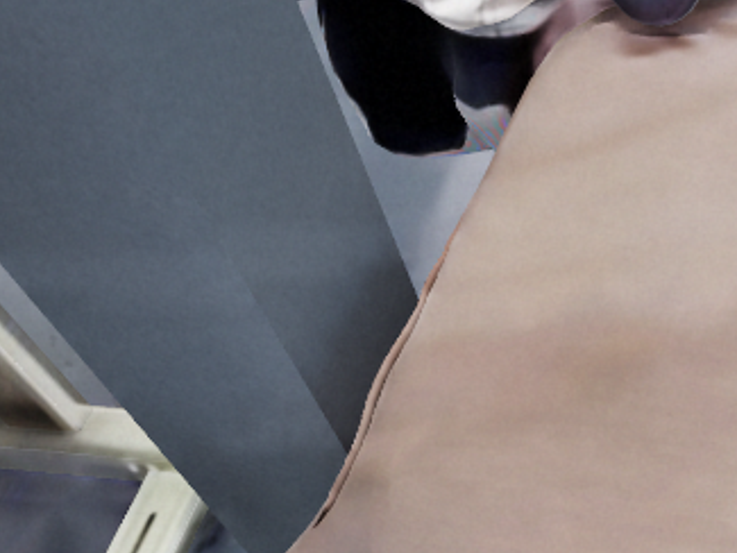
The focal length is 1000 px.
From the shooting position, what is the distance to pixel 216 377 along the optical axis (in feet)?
1.936

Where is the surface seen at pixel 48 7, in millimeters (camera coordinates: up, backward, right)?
(98, -424, -115)

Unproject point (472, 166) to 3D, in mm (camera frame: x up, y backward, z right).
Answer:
(148, -1402, 146)

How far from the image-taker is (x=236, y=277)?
513mm

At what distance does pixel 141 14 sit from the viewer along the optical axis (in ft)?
1.473

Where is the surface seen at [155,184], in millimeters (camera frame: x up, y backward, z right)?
(38, -481, -91)

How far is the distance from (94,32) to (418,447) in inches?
8.79

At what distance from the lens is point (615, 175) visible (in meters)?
0.596

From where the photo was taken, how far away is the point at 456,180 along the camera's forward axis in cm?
139.2

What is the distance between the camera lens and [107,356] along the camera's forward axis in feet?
2.001

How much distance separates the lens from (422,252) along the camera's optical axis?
1310mm

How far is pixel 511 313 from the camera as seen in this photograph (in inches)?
21.16

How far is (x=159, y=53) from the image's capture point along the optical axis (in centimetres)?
45.9
